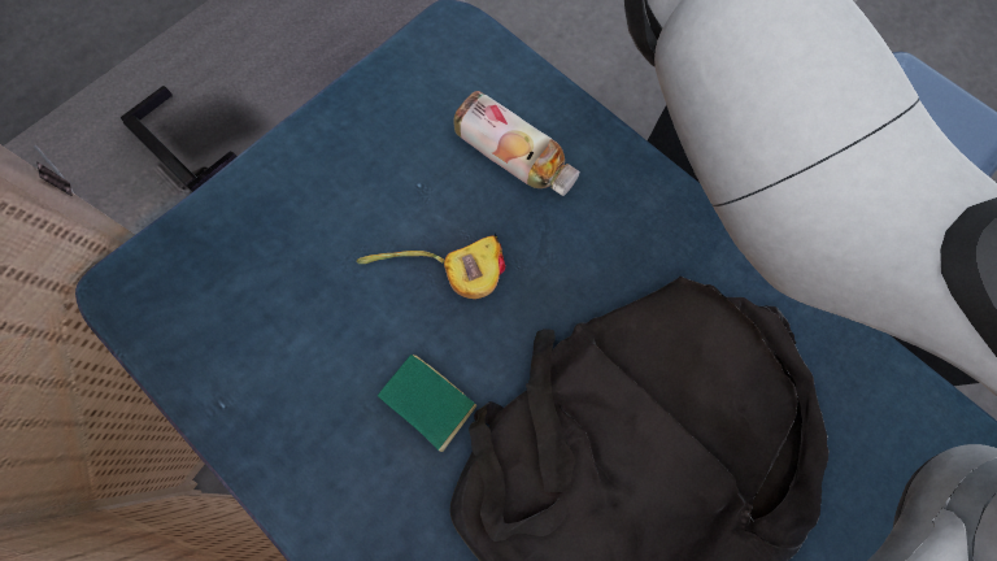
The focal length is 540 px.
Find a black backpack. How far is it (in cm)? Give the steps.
Pixel: (626, 430)
Edge pixels: (474, 418), (822, 418)
Span in pixels = 822 - 474 = 348 px
True span ≈ 41.4 cm
Depth = focal length × true span / span in pixels = 540 × 41.4 / 348 = 64.2 cm
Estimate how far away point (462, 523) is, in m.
0.591
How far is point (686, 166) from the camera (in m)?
0.972
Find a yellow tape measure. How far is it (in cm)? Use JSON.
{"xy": [462, 273], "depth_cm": 67.6}
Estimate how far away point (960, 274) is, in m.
0.225
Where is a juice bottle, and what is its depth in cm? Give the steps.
Pixel: (522, 157)
Edge pixels: (459, 107), (559, 174)
Span in pixels = √((559 - 459)² + (174 - 107)²) = 120 px
True span ≈ 16.1 cm
Depth = focal length × true span / span in pixels = 540 × 16.1 / 120 = 72.5 cm
